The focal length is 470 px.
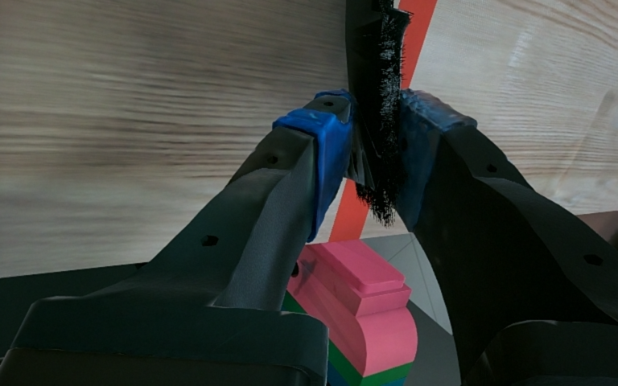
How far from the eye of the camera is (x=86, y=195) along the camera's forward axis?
150 mm

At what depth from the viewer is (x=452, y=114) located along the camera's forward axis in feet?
0.301

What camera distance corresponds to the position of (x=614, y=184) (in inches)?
15.31

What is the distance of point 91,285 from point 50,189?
1.019 ft

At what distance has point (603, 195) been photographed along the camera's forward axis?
0.386 metres

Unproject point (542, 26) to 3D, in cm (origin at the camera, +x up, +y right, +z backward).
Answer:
(8.5, 11.9, -24.2)

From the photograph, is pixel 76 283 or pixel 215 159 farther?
pixel 76 283

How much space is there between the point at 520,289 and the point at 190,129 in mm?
122

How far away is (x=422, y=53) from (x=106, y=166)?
135mm

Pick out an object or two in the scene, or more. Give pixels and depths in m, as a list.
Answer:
- black fur cloth [372, 47]: 0.102 m

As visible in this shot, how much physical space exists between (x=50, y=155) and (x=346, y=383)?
5.71 inches

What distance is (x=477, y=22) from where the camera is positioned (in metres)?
0.214

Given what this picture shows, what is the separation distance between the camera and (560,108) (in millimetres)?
288

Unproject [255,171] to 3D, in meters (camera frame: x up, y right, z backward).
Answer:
(0.003, -0.009, -0.077)

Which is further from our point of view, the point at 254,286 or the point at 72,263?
the point at 72,263

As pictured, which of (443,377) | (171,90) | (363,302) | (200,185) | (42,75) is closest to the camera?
(42,75)

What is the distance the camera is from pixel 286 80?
0.172 m

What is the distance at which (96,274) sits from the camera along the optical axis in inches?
16.45
